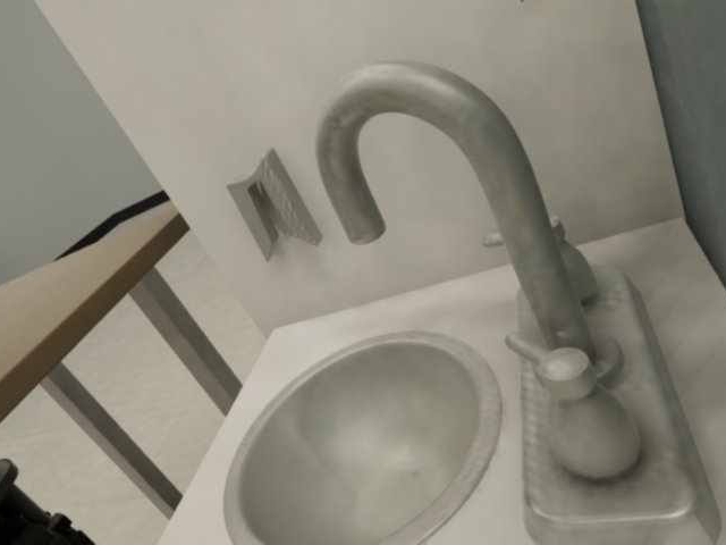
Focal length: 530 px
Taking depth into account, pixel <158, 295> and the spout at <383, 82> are forty-seven centimetres apart.
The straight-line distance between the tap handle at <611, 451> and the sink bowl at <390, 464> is eighteen centimetres.
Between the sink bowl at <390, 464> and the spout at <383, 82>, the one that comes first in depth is the spout.
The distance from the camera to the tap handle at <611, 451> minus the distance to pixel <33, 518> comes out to six centimetres.
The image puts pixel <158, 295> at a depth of fifty-nine centimetres.
